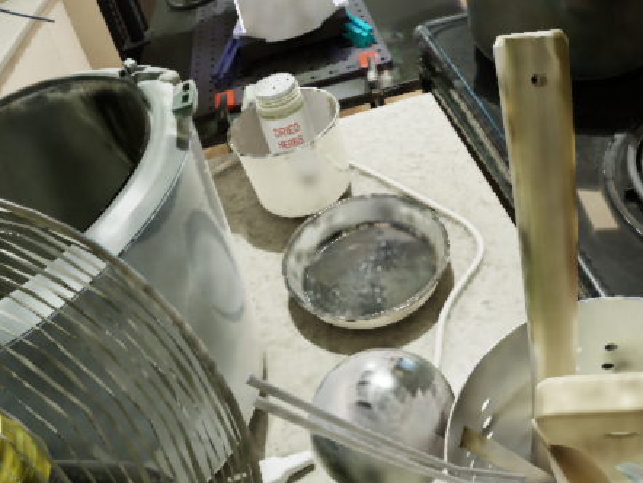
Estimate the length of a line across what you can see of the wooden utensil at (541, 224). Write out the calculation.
True span ≈ 2.1 cm
Endpoints: (516, 227), (577, 220)
Span in the image = sqrt((577 - 516)^2 + (227 - 220)^2) = 61 px
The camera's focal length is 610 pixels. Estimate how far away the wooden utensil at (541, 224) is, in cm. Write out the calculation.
Distance from the camera = focal length * true span / span in the image = 610 * 2.1 / 61 = 21.0 cm
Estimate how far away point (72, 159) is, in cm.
42.8
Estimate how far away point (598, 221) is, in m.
0.448
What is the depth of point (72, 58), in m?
1.629
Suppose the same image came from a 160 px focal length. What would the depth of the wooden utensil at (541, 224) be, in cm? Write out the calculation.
Distance from the camera = focal length * true span / span in the image = 160 * 2.1 / 61 = 5.5 cm
